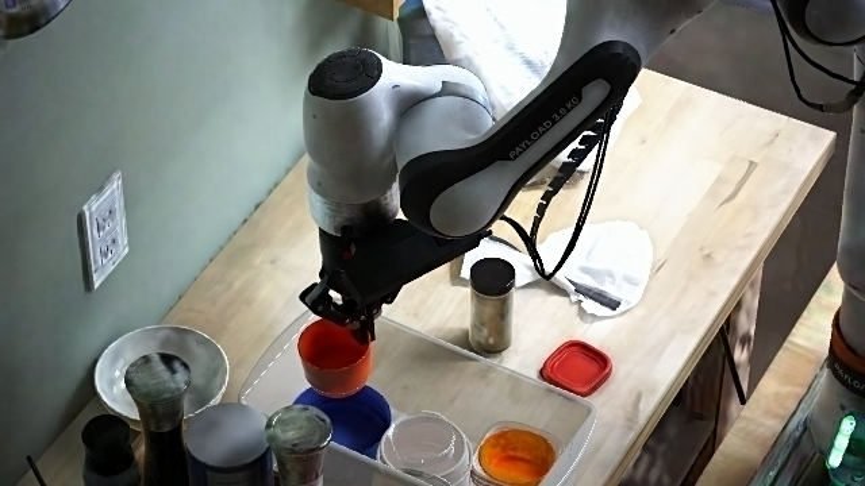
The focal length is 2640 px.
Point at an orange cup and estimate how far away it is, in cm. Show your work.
Position in the image: (339, 359)
Endpoints: (297, 349), (370, 371)
Span in the image = sqrt((370 - 297)^2 + (371 - 349)^2) = 76 px
Real span ≈ 7.7 cm
Distance = focal length * real span / span in the image = 2640 * 7.7 / 76 = 267.5 cm
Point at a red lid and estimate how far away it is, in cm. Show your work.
Position in the image: (572, 375)
Endpoints: (551, 355), (605, 381)
Span in the image = sqrt((605 - 551)^2 + (381 - 355)^2) = 60 px
Real span ≈ 6.7 cm
Distance = focal length * real span / span in the image = 2640 * 6.7 / 60 = 294.8 cm
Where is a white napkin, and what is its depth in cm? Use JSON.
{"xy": [614, 246], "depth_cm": 299.3}
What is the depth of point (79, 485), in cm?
275.2
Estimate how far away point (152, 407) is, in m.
2.583
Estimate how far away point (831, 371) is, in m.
2.740
